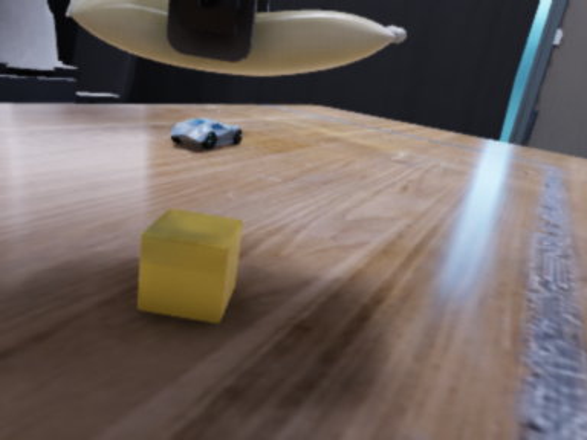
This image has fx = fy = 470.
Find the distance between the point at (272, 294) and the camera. 6.4 in.
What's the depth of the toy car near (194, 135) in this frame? 14.3 in.
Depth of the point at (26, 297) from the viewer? 5.4 in.
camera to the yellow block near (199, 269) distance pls 5.2 in.
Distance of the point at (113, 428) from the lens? 3.8 in.
